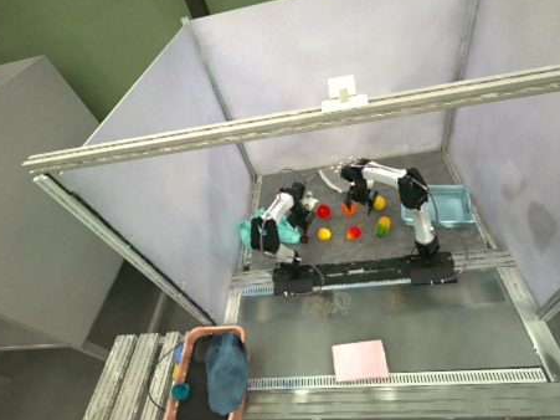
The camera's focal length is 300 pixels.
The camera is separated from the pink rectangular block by one hundred eleven centimetres.
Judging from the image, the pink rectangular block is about nineteen centimetres long.
